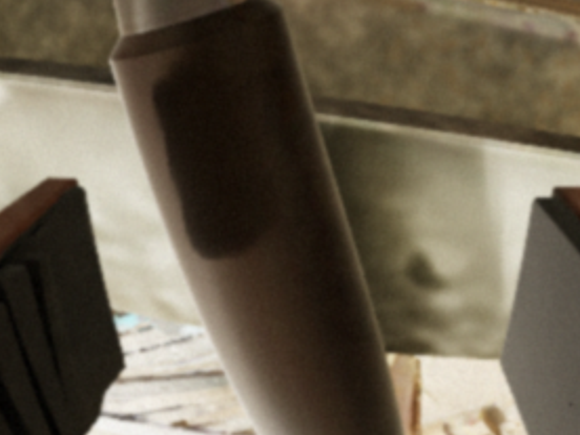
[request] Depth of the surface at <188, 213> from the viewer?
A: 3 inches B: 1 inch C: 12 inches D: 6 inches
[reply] A
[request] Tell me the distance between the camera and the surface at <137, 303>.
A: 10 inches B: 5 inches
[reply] B
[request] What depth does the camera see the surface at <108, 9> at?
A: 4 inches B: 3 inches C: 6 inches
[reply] C
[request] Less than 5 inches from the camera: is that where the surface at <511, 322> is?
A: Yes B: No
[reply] A
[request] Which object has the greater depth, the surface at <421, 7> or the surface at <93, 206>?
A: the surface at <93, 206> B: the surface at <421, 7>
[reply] B
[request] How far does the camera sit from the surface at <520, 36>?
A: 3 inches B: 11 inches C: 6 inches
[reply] C
